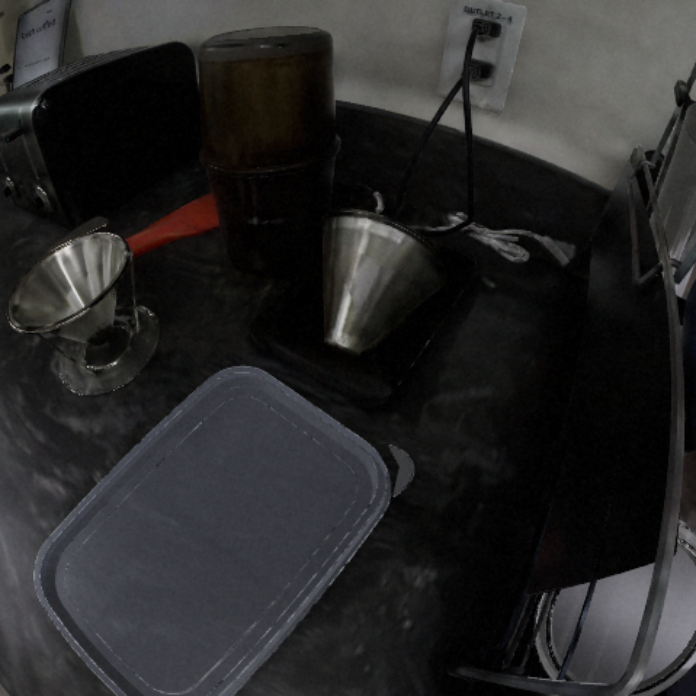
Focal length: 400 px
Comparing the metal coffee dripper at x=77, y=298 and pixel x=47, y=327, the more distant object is the metal coffee dripper at x=77, y=298.
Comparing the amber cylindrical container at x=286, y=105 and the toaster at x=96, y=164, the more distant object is the toaster.
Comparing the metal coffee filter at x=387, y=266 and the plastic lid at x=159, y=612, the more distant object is the metal coffee filter.
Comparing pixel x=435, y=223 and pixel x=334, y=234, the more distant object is pixel x=435, y=223.
